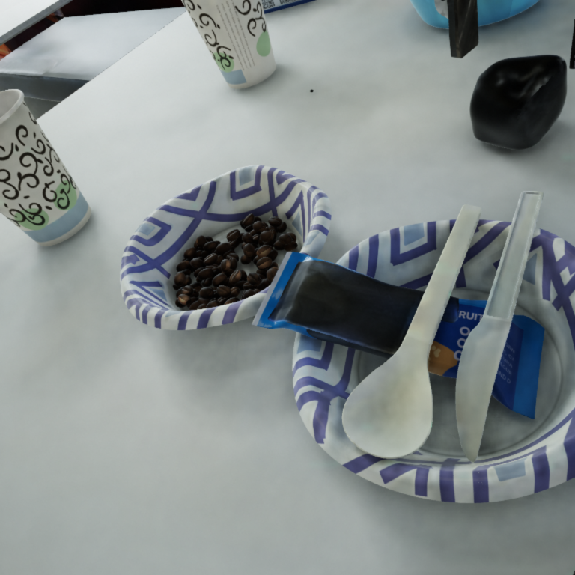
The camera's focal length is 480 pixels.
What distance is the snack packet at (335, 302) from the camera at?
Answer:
about 237 mm
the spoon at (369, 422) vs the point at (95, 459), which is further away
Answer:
the point at (95, 459)
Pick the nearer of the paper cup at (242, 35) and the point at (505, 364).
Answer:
the point at (505, 364)
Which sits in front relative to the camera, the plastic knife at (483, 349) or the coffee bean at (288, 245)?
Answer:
the plastic knife
